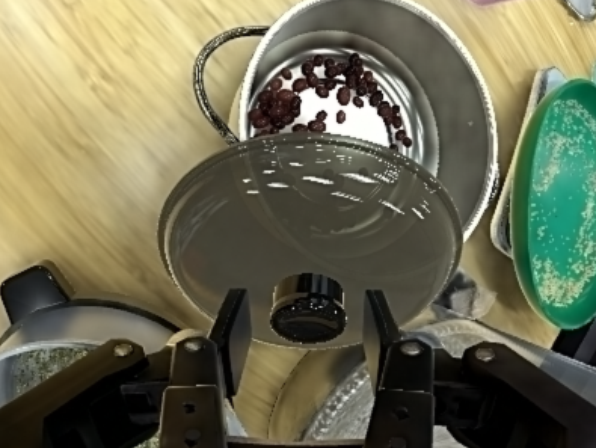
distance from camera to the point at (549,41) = 262 mm
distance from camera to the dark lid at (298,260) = 130 mm
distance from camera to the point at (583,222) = 253 mm
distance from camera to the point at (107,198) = 161 mm
